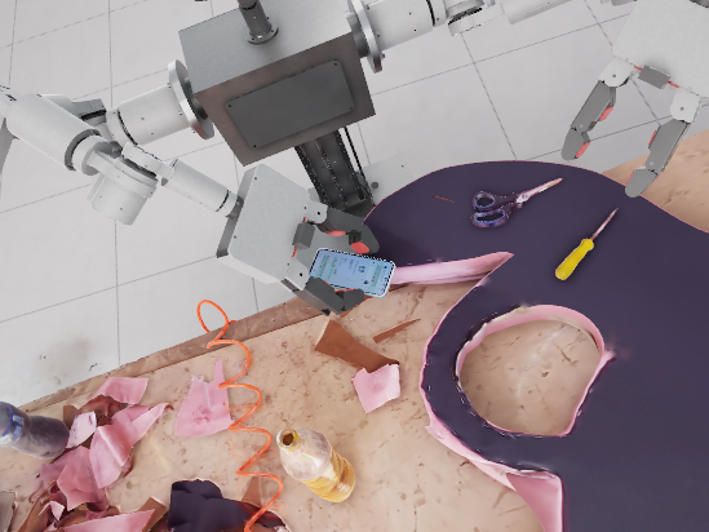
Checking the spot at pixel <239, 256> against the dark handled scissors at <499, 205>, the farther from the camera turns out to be the dark handled scissors at <499, 205>.
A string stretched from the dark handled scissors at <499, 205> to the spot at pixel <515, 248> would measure 100 millimetres.
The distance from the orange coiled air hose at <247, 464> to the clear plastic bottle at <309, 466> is 285 millimetres.
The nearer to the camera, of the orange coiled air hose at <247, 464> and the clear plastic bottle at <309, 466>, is the clear plastic bottle.
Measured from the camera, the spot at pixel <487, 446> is 1016 millimetres away.
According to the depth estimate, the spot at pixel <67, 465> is 1238 millimetres from the camera.
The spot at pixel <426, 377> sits 1091 millimetres from the camera.
